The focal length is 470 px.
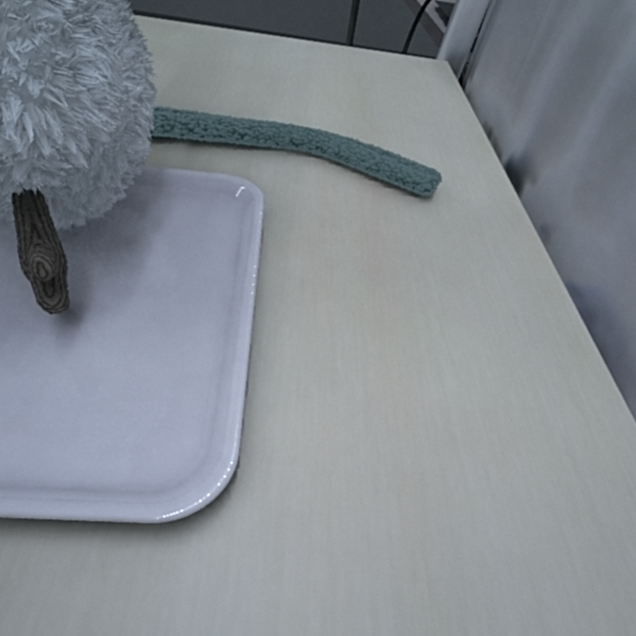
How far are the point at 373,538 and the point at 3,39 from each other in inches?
9.13

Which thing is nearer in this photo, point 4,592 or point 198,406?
point 4,592

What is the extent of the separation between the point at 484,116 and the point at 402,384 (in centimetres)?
49.6

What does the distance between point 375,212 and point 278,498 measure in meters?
0.25

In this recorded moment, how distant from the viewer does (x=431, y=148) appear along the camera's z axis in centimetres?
47.1

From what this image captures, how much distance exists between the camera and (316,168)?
0.41 meters

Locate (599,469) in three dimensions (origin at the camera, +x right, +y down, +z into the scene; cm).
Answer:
(14.1, 7.6, 23.6)

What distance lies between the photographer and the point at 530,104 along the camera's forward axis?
49.5 cm

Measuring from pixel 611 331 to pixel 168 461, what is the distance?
31.1 cm

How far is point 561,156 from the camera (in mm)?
445

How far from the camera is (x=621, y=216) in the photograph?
1.123 ft

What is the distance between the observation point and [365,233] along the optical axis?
1.162 ft

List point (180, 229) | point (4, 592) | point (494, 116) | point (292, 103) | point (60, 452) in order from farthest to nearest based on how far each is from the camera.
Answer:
point (494, 116), point (292, 103), point (180, 229), point (60, 452), point (4, 592)

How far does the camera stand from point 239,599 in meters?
0.17

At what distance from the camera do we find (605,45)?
0.40 m

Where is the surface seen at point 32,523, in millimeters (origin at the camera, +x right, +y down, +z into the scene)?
(-114, 82, 182)

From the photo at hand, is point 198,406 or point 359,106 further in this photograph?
point 359,106

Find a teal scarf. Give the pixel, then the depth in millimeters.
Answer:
[179,124], 402 millimeters
